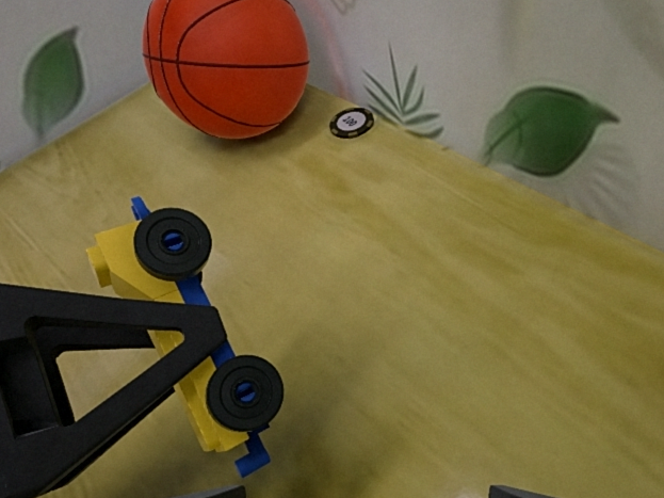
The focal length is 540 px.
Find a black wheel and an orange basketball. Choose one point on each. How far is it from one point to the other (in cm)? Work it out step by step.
Black wheel: at (193, 262), depth ≈ 20.1 cm
Orange basketball: at (217, 38), depth ≈ 38.3 cm
Offset in the image plane ≈ 16.9 cm
Depth offset = 38.3 − 20.1 = 18.2 cm
Total distance = √(offset in the image plane² + depth offset²) = √(16.9² + 18.2²) = 24.8 cm
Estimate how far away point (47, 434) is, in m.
0.160
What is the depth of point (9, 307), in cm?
16.6
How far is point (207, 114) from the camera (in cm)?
41.5
